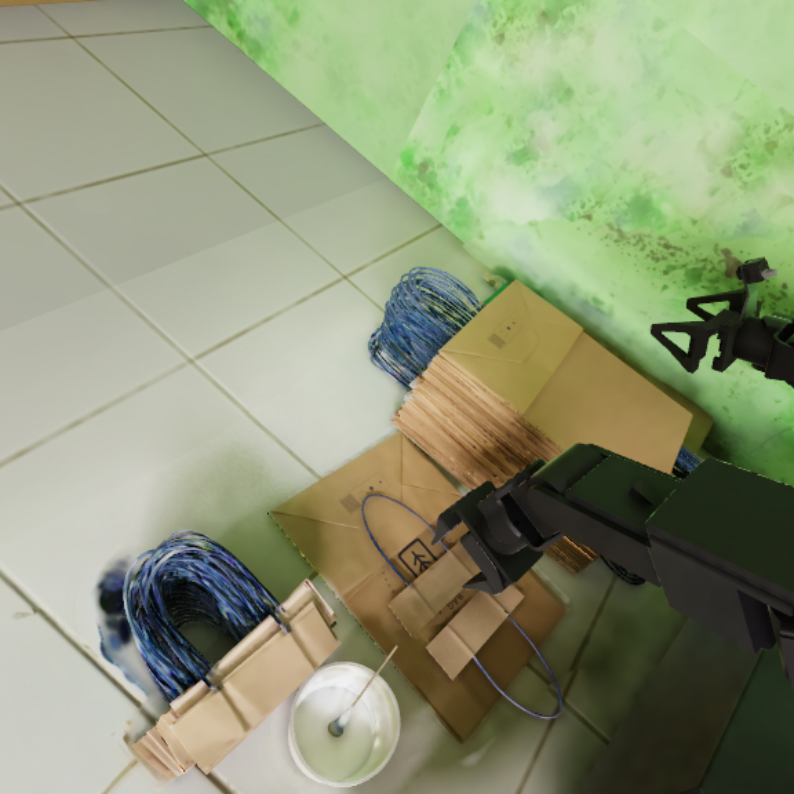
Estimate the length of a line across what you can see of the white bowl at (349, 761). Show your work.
Physical size ≈ 10.6 cm
Opposite edges: (289, 724), (399, 724)
Size in the image = 399 - 289 = 110 px
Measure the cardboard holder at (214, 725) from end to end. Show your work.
Physical size ≈ 15.8 cm
Opposite edges: (187, 751), (330, 625)
Size in the image = sqrt((330 - 187)^2 + (751 - 625)^2) = 191 px
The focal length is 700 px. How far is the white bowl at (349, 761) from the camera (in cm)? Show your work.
Distance from the camera = focal length * physical size / size in the image = 700 * 10.6 / 110 = 67.5 cm
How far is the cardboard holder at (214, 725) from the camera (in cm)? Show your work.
Distance from the camera = focal length * physical size / size in the image = 700 * 15.8 / 191 = 57.9 cm
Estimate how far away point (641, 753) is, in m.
0.676
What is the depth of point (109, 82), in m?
1.122
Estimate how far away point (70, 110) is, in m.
1.038
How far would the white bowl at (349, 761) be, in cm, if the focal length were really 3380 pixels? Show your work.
Distance from the camera = focal length * physical size / size in the image = 3380 * 10.6 / 110 = 325.7 cm
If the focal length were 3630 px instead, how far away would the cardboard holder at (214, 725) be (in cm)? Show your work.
Distance from the camera = focal length * physical size / size in the image = 3630 * 15.8 / 191 = 300.3 cm
